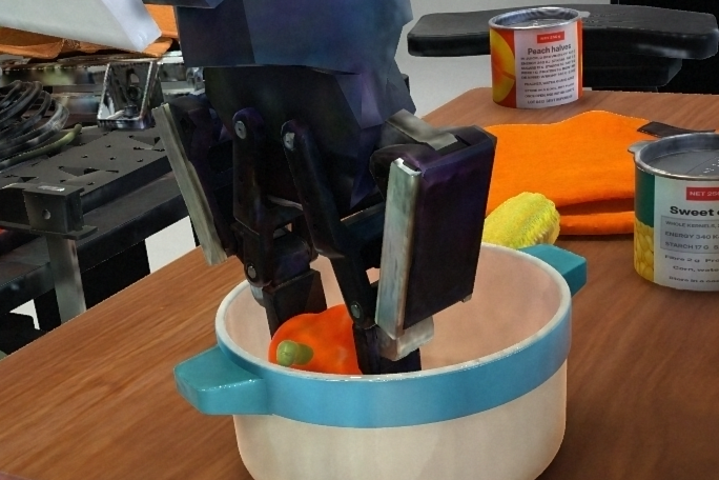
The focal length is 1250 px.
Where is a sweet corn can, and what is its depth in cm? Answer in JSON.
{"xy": [716, 243], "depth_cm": 55.4}
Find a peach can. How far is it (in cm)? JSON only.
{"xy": [528, 73], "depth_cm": 87.3}
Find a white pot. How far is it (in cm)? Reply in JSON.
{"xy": [480, 432], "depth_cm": 40.0}
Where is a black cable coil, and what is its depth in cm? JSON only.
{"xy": [7, 112], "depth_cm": 87.2}
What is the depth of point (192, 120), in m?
0.427
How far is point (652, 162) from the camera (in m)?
0.590
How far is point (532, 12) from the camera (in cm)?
91.4
